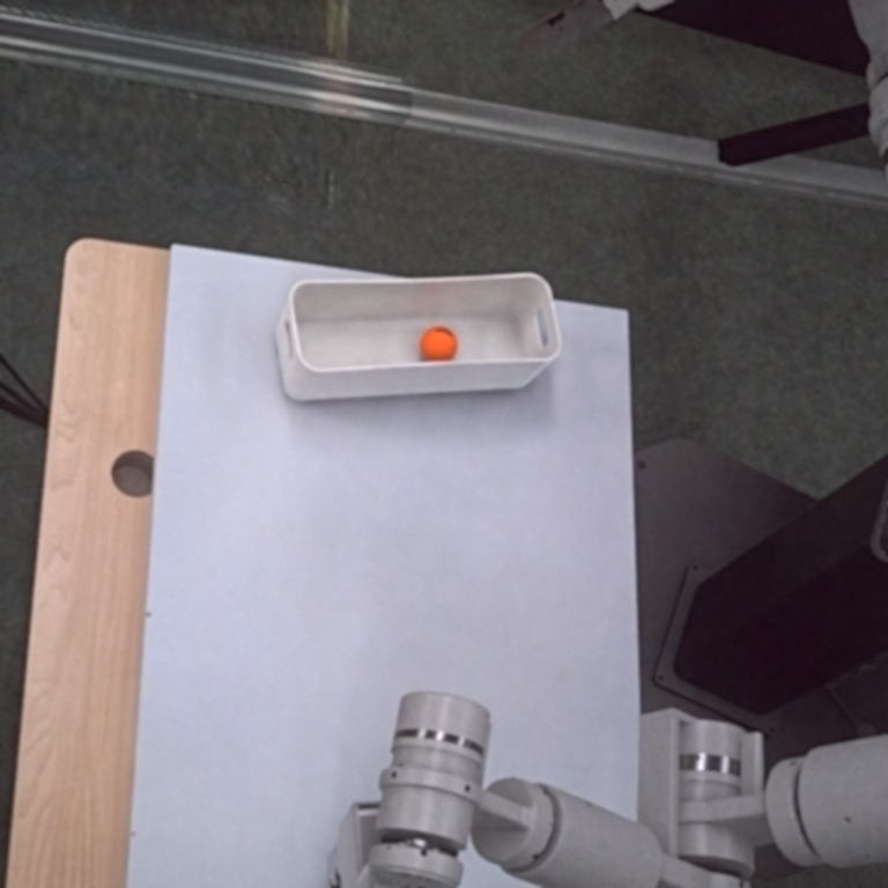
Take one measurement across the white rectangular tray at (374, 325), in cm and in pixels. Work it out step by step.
Physical size ≈ 29.1 cm
Edge pixels: (277, 341), (558, 325)
Apparent size = √((558 - 277)² + (341 - 325)²) = 281 px
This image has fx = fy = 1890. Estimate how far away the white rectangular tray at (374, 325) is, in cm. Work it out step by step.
Distance from the camera = focal length · physical size / apparent size = 1890 · 29.1 / 281 = 195.7 cm
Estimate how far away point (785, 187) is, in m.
3.049
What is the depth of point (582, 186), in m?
2.955
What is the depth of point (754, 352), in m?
2.940
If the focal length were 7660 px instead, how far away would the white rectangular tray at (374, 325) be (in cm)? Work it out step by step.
Distance from the camera = focal length · physical size / apparent size = 7660 · 29.1 / 281 = 793.3 cm
